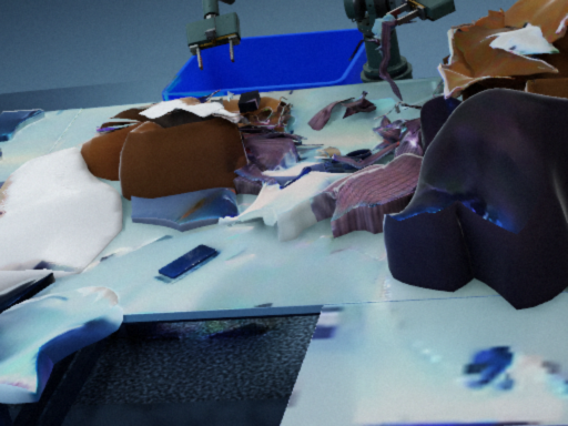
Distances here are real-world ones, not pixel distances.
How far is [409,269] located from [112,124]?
1.331 metres

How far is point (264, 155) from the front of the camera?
418.7 cm

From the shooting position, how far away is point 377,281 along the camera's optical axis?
11.917 feet

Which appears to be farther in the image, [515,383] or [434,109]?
[434,109]

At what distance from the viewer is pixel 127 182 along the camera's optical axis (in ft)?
13.927

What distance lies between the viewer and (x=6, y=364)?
355.2 cm

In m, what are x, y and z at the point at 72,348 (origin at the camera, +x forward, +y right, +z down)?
(3.609, -0.477, 0.307)

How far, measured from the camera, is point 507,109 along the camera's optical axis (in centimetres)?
370.5

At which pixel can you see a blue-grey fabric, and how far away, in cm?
(188, 205), 409.7 cm

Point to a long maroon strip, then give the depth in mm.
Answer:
[384,37], 4385 mm

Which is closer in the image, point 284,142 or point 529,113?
point 529,113

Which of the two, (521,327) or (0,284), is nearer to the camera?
(521,327)

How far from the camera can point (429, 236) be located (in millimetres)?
3501

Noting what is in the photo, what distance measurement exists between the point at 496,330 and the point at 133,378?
1788mm

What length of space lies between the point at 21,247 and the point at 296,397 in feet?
3.446

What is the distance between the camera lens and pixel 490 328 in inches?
132.45

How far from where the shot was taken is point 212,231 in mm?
4012

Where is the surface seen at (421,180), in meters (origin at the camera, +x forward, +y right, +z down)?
(3.723, 0.319, -0.076)

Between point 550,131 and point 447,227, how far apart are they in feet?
1.167

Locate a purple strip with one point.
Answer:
(317, 119)
